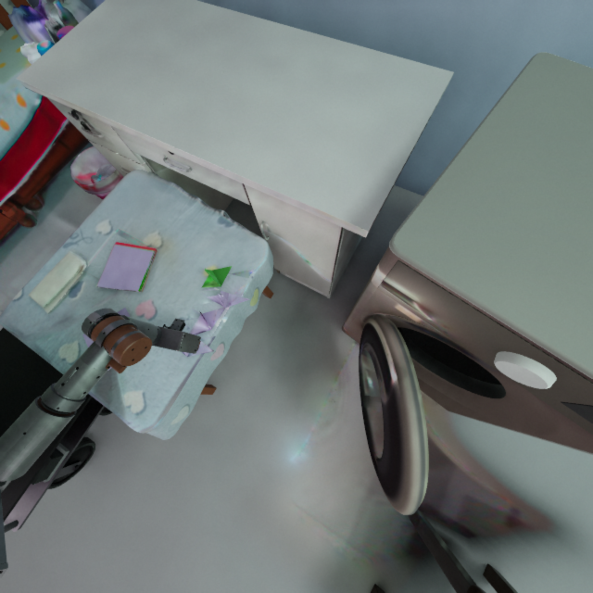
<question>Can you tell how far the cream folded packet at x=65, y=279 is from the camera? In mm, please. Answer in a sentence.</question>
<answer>The cream folded packet at x=65, y=279 has a depth from the camera of 835 mm.</answer>
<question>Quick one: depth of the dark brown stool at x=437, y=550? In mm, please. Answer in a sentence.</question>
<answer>Measured from the camera, the dark brown stool at x=437, y=550 is 771 mm away.</answer>
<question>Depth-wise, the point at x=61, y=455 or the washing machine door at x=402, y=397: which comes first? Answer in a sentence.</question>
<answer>When the point at x=61, y=455 and the washing machine door at x=402, y=397 are compared by distance to the camera, the closer is the washing machine door at x=402, y=397.</answer>
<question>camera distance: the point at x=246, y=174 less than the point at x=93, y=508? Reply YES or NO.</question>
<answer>YES.</answer>
